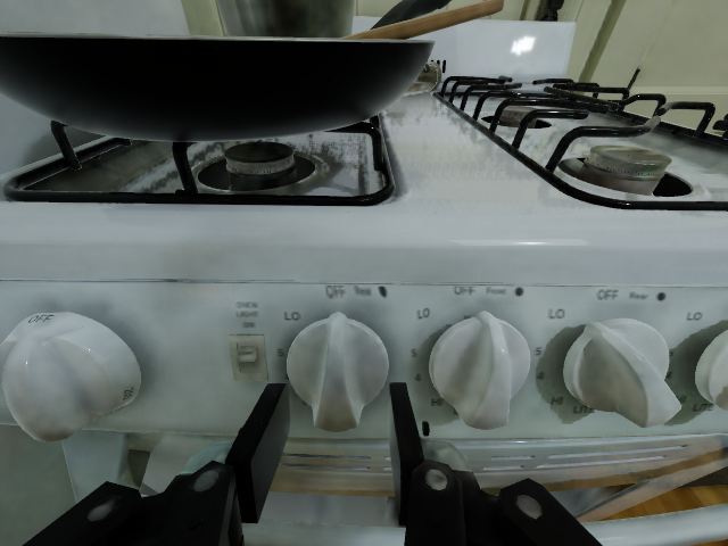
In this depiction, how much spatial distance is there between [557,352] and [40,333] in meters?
0.250

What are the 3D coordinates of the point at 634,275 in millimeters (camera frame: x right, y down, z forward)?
(136, 1, 143)

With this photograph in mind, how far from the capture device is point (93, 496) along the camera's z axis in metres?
0.063

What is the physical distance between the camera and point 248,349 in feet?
0.467

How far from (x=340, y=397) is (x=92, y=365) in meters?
0.115

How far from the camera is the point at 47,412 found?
0.122m

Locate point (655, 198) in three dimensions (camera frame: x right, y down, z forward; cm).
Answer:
(22.5, -5.8, 21.9)

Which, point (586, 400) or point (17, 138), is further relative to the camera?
point (17, 138)

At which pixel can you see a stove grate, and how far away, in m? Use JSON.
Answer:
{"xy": [582, 104], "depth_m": 0.258}

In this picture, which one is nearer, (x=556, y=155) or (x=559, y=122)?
(x=556, y=155)

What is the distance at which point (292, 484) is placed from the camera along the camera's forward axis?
0.827 feet

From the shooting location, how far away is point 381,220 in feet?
0.466

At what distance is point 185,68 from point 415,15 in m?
0.314

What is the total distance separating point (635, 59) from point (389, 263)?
0.800m

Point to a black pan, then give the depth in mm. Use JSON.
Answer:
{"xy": [196, 83], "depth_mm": 102}

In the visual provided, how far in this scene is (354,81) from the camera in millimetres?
125

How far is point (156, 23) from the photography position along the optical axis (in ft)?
1.292

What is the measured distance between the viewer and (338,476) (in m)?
0.233

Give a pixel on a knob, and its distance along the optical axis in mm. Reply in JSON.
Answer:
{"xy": [331, 352], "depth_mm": 121}

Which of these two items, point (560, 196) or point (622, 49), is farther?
point (622, 49)
